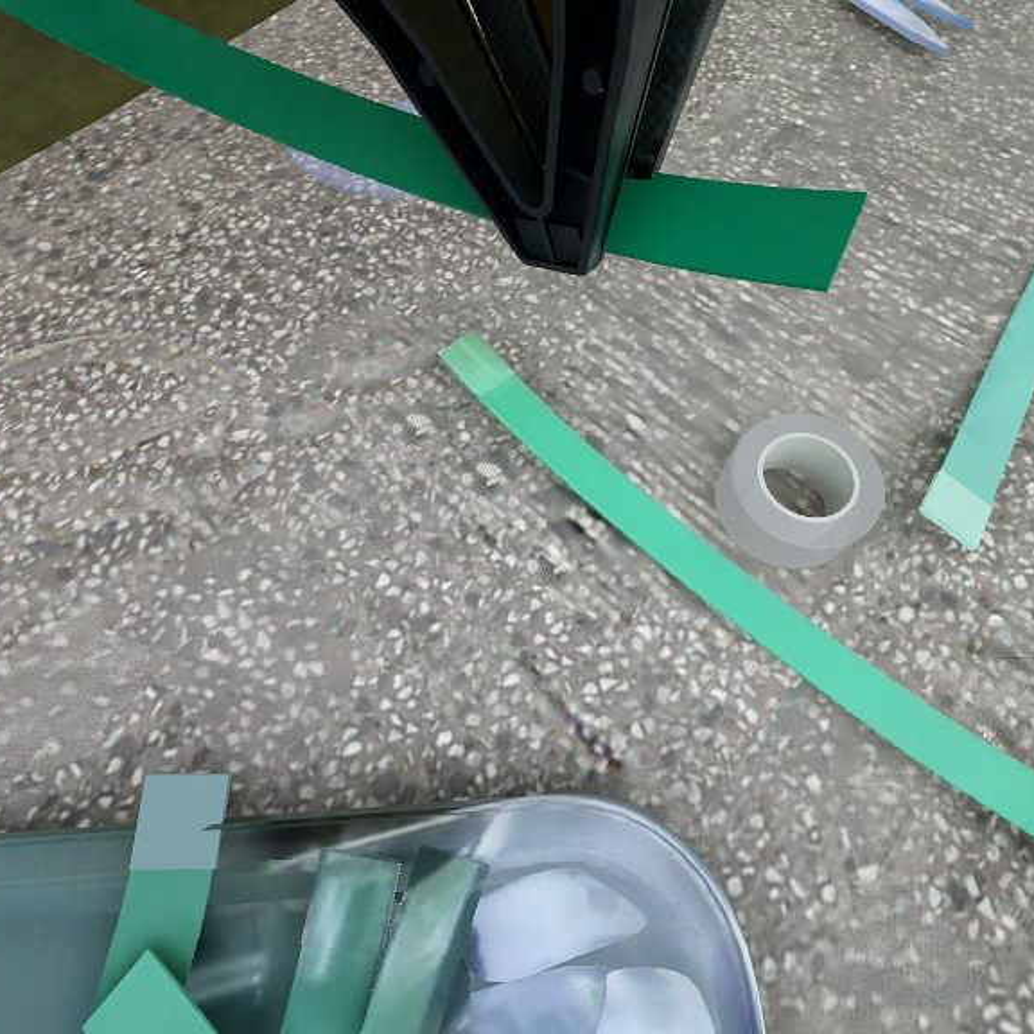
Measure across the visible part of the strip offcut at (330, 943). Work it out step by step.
Actual span ≈ 1.6 cm
Edge pixels: (301, 937), (380, 955)
Span in pixels = √((380 − 301)² + (955 − 937)²) = 81 px
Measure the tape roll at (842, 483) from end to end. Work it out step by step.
Actual span ≈ 4.4 cm
Edge pixels: (755, 559), (843, 427)
Span in pixels = √((843 − 755)² + (559 − 427)²) = 159 px
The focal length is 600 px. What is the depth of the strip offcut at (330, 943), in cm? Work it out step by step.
Distance from the camera = focal length × actual span / span in pixels = 600 × 1.6 / 81 = 11.9 cm
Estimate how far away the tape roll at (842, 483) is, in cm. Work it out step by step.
Distance from the camera = focal length × actual span / span in pixels = 600 × 4.4 / 159 = 16.6 cm
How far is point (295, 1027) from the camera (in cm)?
12.0
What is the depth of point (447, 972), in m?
0.12
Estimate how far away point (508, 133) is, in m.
0.09
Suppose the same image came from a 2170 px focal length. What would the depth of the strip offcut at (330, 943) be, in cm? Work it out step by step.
Distance from the camera = focal length × actual span / span in pixels = 2170 × 1.6 / 81 = 42.9 cm
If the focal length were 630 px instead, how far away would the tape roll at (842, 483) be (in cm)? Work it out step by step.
Distance from the camera = focal length × actual span / span in pixels = 630 × 4.4 / 159 = 17.4 cm
